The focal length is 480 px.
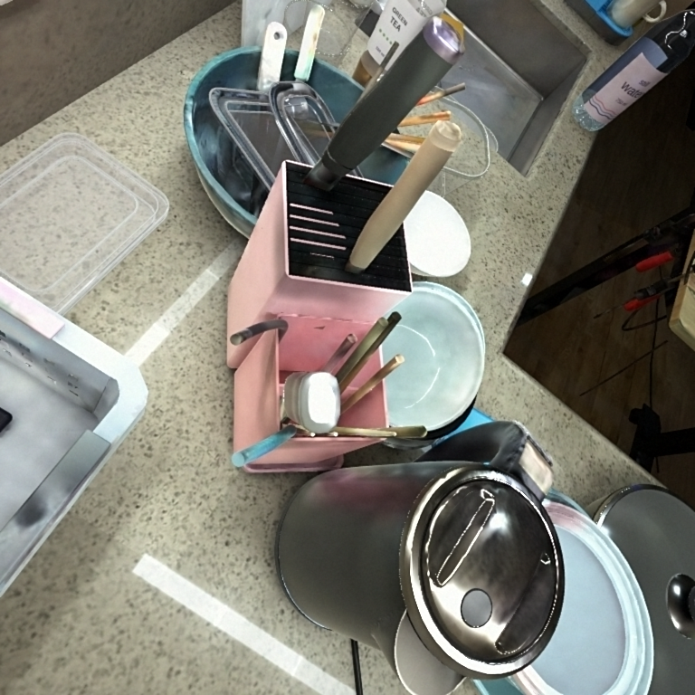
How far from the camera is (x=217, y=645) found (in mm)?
430

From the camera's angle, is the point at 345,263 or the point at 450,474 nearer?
the point at 450,474

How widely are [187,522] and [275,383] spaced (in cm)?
19.7

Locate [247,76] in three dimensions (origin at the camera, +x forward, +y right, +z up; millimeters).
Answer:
(550, -115, 311)

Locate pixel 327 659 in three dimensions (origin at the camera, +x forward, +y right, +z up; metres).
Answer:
(0.463, -0.020, -0.302)

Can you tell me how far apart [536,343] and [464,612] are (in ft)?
5.90

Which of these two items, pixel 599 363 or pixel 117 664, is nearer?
pixel 117 664

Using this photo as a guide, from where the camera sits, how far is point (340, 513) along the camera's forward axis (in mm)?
366

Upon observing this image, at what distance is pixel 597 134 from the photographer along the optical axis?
989mm

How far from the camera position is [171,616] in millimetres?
423

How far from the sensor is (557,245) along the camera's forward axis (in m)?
2.18

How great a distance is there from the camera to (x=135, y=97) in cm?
57.4

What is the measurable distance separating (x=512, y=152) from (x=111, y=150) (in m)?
0.89

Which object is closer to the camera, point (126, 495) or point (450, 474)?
point (450, 474)

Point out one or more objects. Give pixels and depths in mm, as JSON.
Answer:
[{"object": "dark grey handled knife", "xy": [445, 53], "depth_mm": 253}, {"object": "water bottle", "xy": [615, 84], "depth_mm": 880}]

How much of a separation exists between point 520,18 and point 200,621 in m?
1.34

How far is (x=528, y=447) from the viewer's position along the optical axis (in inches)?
14.09

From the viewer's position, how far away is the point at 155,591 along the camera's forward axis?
42.4 centimetres
